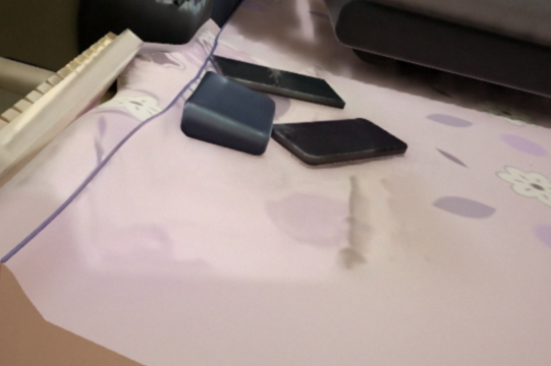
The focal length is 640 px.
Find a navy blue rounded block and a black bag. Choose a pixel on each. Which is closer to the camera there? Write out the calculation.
Navy blue rounded block: at (235, 107), depth ≈ 63.8 cm
Black bag: at (166, 1), depth ≈ 75.5 cm
Depths: 63.8 < 75.5
Closer: navy blue rounded block
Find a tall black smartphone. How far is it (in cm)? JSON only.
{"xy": [321, 88], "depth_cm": 82.0}
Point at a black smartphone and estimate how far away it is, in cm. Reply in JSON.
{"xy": [313, 148], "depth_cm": 64.7}
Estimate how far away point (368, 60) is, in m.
0.982
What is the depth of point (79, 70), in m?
0.538
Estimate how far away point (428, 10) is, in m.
0.896
